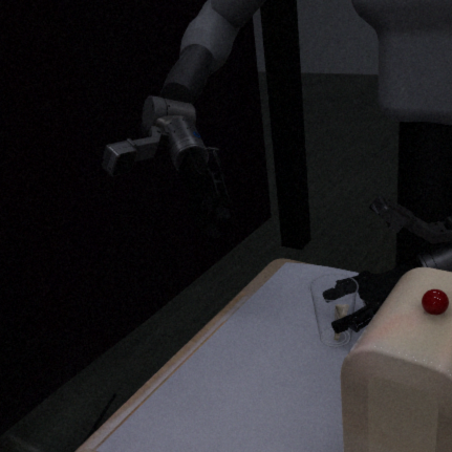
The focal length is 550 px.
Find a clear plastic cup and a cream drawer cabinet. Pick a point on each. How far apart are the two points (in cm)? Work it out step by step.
Clear plastic cup: at (334, 306), depth ≈ 76.7 cm
Cream drawer cabinet: at (389, 379), depth ≈ 48.7 cm
Gap across the image ≈ 3.9 cm
Depth gap = 76.7 - 48.7 = 28.0 cm
Distance = √(gap across the image² + depth gap²) = √(3.9² + 28.0²) = 28.3 cm
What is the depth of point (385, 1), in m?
0.811
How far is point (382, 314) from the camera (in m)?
0.535
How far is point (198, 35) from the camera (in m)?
1.019
